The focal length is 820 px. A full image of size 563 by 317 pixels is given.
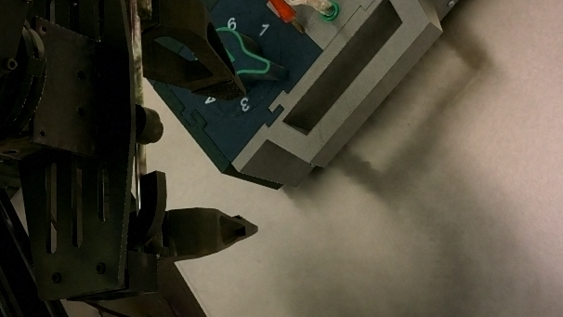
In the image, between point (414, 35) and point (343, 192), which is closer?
point (414, 35)

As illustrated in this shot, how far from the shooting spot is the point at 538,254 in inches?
20.83

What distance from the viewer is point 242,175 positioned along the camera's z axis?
0.59 meters

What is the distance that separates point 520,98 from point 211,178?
0.26 m

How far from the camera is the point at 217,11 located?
59.8cm

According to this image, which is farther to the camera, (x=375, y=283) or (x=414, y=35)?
(x=375, y=283)

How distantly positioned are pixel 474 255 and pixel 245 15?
22.8 centimetres

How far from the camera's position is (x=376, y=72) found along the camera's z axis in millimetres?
517

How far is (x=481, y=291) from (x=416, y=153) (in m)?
0.11

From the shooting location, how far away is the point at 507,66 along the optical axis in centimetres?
56.2

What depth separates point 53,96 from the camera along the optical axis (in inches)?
12.03

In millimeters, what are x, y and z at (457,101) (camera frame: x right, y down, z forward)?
(123, -39, 577)

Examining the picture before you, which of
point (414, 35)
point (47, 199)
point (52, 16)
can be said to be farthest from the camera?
point (52, 16)

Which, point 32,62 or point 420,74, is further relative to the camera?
point 420,74

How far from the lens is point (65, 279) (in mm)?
319

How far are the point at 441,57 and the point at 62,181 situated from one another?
33.9 cm

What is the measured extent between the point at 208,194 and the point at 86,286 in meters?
0.37

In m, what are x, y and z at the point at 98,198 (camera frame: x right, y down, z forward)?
(-0.071, 0.015, 0.317)

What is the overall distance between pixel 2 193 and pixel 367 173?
1.298 feet

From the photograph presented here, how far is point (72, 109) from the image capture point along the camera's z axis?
0.31 meters

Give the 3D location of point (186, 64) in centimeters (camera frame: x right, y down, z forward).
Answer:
(-4.8, -4.8, 41.7)

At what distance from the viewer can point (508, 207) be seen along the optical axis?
0.55 meters

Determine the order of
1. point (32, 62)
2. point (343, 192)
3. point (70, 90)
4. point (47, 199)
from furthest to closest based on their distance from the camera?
point (343, 192)
point (47, 199)
point (70, 90)
point (32, 62)
